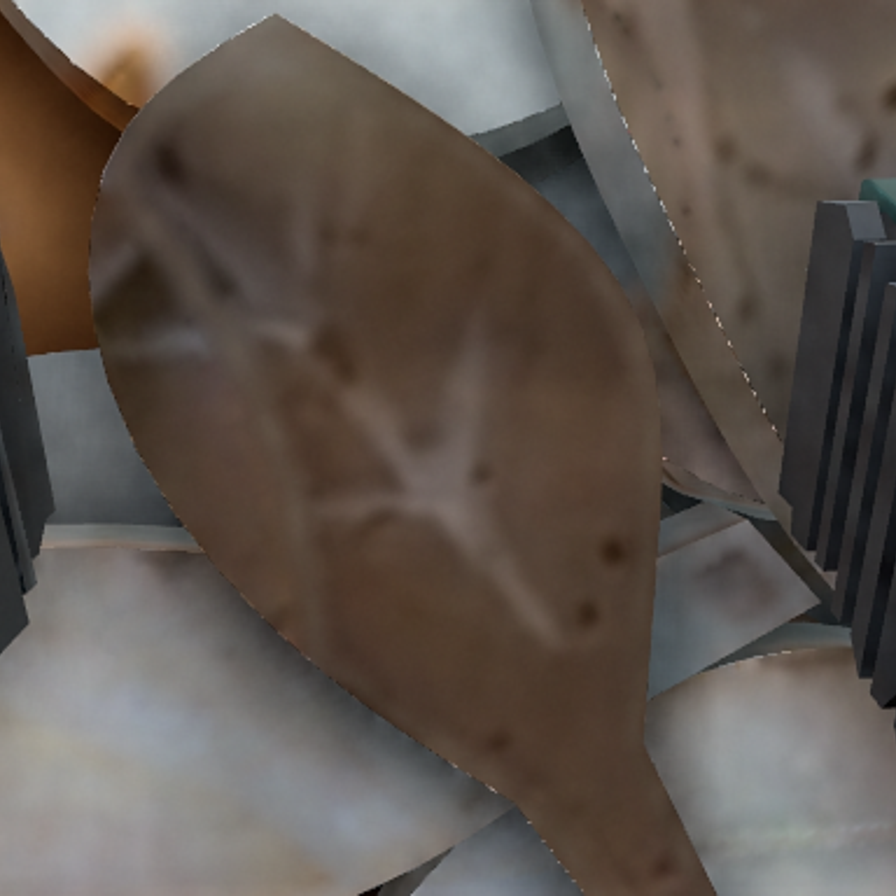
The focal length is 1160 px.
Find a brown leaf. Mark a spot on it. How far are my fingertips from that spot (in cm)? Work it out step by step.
Where the fingertips would meet: pixel (424, 355), depth ≈ 8.2 cm
Brown leaf: pixel (344, 463), depth ≈ 8.9 cm
Forward = object depth - fingertip depth = 8.9 - 8.2 = 0.7 cm
Right of the fingertips ≈ -0.7 cm
Down from the fingertips ≈ 0.8 cm
Total distance = √(forward² + right² + down²) = √(0.7² + (-0.7)² + 0.8²) = 1.3 cm
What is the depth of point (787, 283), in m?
0.095
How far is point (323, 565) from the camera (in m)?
0.090
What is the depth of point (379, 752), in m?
0.103
